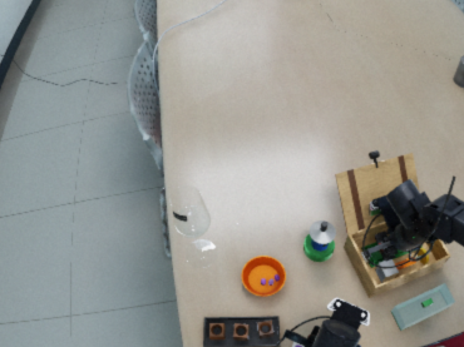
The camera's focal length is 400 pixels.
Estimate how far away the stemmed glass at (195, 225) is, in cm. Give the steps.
True span ~ 6.8 cm
Edges: (177, 232), (210, 220)
Span in the image = sqrt((210 - 177)**2 + (232 - 220)**2) = 35 px
Depth = focal length * true span / span in the image = 400 * 6.8 / 35 = 77.7 cm
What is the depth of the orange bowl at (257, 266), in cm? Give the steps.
True span ~ 9.5 cm
Edges: (248, 291), (278, 261)
Span in the image = sqrt((278 - 248)**2 + (291 - 261)**2) = 42 px
Depth = focal length * true span / span in the image = 400 * 9.5 / 42 = 90.5 cm
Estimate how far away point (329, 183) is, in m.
1.020
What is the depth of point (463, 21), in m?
1.583
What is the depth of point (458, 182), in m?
1.042
